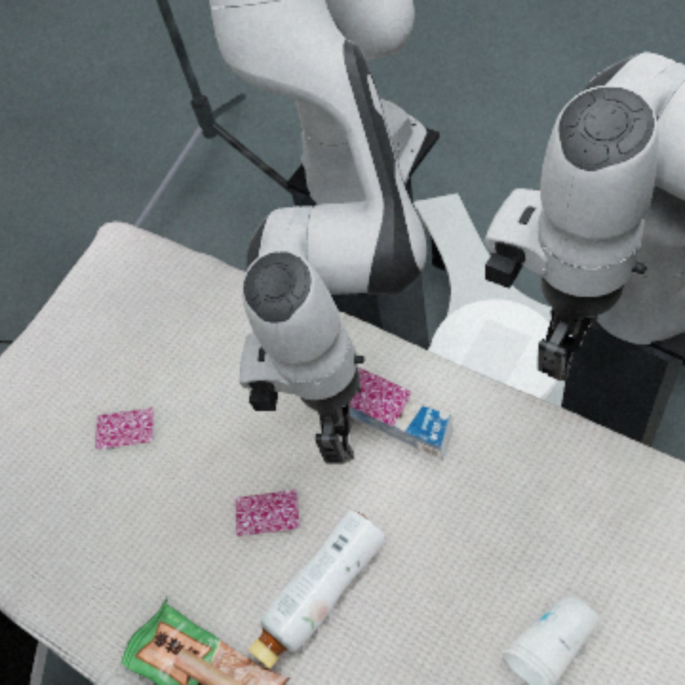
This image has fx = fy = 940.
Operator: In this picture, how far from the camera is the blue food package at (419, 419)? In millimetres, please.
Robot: 1253
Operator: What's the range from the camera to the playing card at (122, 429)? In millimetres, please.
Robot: 1367
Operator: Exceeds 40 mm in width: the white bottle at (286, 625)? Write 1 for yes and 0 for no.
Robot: 1
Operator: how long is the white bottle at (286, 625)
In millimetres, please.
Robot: 194
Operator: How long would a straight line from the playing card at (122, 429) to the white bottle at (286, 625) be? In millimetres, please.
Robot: 400
